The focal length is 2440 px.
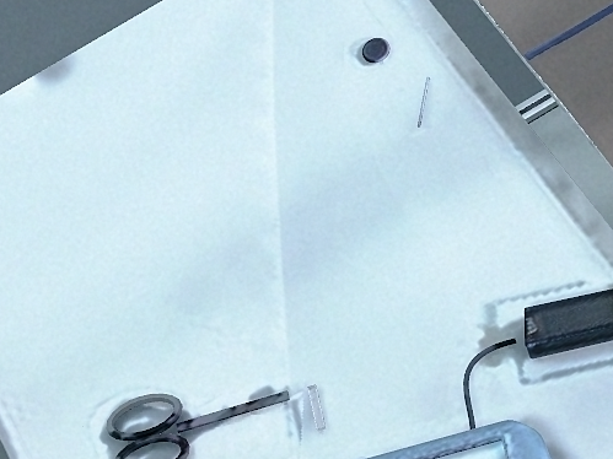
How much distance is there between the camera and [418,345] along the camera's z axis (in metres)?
2.55

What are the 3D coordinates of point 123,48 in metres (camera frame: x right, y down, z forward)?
(-0.218, -0.216, 2.900)

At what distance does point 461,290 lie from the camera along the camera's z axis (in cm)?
257.5

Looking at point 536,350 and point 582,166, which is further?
point 582,166

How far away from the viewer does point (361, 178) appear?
2694 millimetres

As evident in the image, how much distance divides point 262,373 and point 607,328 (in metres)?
0.37

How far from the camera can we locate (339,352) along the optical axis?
257.2 cm

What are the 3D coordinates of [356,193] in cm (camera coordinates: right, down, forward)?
(5.5, -4.0, 268.4)

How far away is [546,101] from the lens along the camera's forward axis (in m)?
3.48

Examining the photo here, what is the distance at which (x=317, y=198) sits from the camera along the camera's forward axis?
2695 mm

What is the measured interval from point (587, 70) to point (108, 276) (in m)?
0.57

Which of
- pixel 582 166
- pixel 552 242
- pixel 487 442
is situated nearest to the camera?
pixel 487 442

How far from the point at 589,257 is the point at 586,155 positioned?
877mm

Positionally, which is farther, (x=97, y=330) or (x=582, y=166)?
(x=582, y=166)

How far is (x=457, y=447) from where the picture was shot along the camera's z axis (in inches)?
95.42

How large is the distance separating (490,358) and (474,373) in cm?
2.3

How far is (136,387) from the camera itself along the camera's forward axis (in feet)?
8.58
